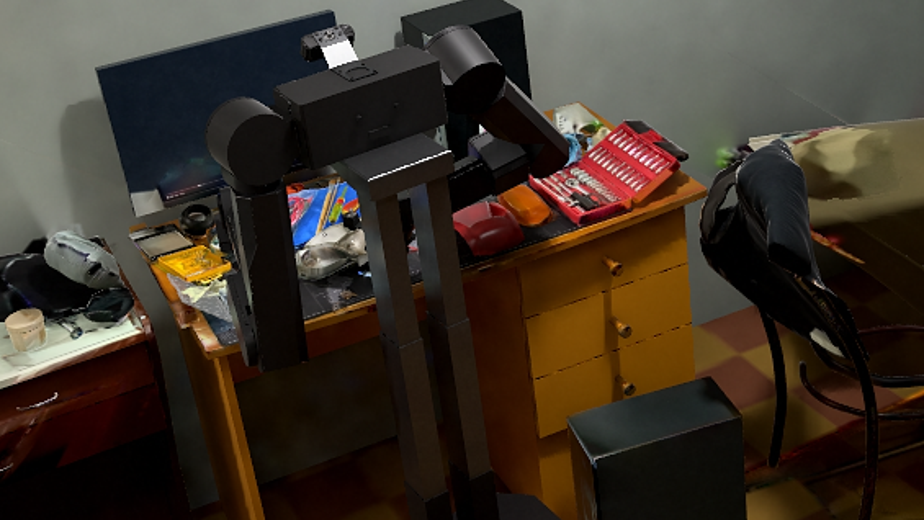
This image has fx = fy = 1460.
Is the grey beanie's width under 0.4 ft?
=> yes
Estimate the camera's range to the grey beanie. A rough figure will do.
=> Its depth is about 9 ft.
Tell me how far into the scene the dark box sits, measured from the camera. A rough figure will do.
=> Maybe 10 ft.
